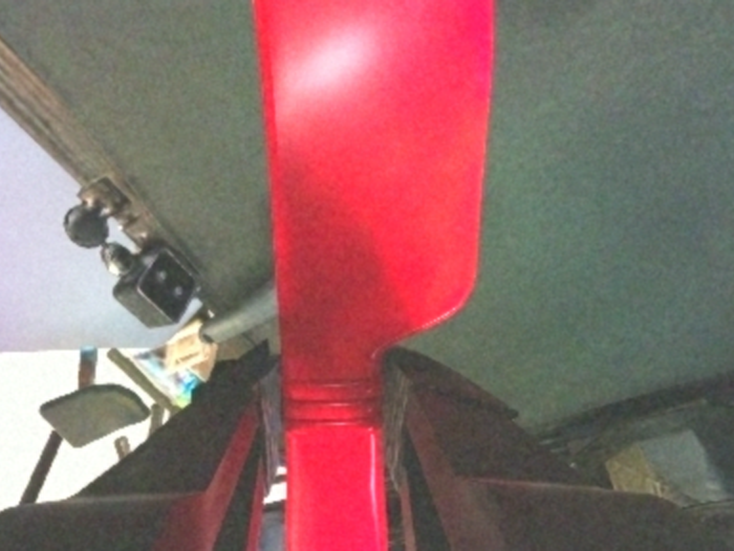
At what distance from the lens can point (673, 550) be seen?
0.042 m

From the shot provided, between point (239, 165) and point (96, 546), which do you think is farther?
point (239, 165)

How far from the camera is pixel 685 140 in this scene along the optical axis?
32.6cm

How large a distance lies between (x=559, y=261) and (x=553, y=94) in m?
0.141

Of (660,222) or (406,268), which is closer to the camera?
(406,268)

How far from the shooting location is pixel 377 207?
0.297 ft

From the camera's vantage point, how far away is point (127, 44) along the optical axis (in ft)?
0.843

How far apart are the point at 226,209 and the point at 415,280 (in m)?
0.267

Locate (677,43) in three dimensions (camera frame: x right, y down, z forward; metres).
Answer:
(0.174, -0.131, 0.283)

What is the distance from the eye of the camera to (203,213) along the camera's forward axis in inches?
13.20

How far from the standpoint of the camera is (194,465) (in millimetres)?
62

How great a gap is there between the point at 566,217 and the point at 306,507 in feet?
1.024

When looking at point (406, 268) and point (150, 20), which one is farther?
point (150, 20)

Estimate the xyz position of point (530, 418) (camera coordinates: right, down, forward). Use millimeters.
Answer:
(182, 160, 552)

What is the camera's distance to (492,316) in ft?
1.413

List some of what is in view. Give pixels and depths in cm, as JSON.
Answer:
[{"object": "knife", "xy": [367, 176], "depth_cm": 8.8}, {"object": "toy frying pan", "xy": [245, 310], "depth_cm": 36.1}]

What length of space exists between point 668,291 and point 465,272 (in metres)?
0.402

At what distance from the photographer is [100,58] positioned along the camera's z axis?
260 mm
